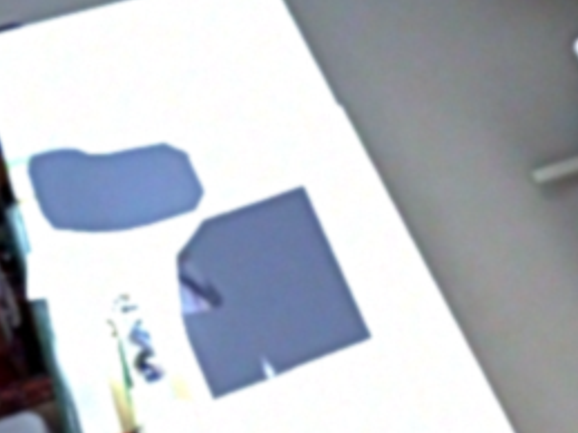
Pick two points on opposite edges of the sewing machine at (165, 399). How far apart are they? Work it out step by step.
Actual size ≈ 18.0 cm
Opposite edges: (118, 415), (191, 391)
Size in pixels = sqrt((191 - 118)^2 + (415 - 391)^2) = 77 px
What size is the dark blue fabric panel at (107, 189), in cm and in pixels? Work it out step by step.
Actual size ≈ 45.8 cm
Opposite edges: (33, 194), (202, 183)
Size in pixels = sqrt((202 - 33)^2 + (194 - 183)^2) = 169 px
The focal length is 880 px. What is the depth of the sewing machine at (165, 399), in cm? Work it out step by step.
Distance from the camera = focal length * actual size / size in pixels = 880 * 18.0 / 77 = 205.7 cm
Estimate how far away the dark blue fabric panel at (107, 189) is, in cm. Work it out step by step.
Distance from the camera = focal length * actual size / size in pixels = 880 * 45.8 / 169 = 238.5 cm
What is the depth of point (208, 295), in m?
2.23
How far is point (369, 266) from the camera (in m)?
2.30
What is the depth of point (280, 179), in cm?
243.2
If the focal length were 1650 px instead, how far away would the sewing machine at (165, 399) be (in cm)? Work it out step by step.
Distance from the camera = focal length * actual size / size in pixels = 1650 * 18.0 / 77 = 385.7 cm
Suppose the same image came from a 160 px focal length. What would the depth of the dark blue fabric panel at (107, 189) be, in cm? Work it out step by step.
Distance from the camera = focal length * actual size / size in pixels = 160 * 45.8 / 169 = 43.4 cm
